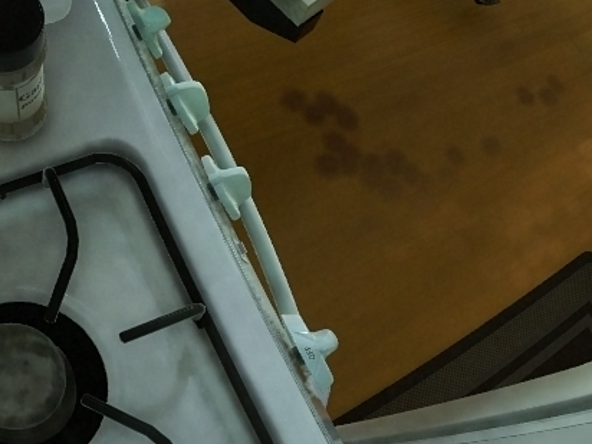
Operator: If I'm looking through this camera, how far away is point <357, 10>?
A: 1.76 meters B: 3.11 meters C: 5.53 meters D: 0.99 meters
Robot: A
Operator: please estimate depth for point <507, 125>
A: 1.19 meters B: 1.78 meters C: 0.80 meters
Robot: B
Operator: Okay, point <377, 115> versus point <89, 76>: which one's closer to the camera?
A: point <377, 115> B: point <89, 76>
Robot: B
Operator: Point <365, 61> is how far from the camera?
A: 17.91 meters B: 1.71 meters C: 3.74 meters D: 8.18 meters
Robot: B
Operator: how far is point <230, 134> from point <357, 10> in real life
A: 0.51 meters B: 0.29 meters C: 0.17 meters
Robot: A
Operator: If I drew a straight line from point <89, 76> to point <365, 61>, how long would it be?
A: 2.50 meters B: 4.72 meters C: 0.70 meters D: 1.33 meters
Robot: D
Operator: How long would a straight line from point <507, 125> to point <377, 115> be?
A: 0.24 meters B: 0.15 meters C: 0.10 meters D: 0.37 meters
Robot: D
Operator: How far away from the viewer does point <230, 134> sit?
A: 1.52 meters B: 2.84 meters C: 5.30 meters
Robot: A
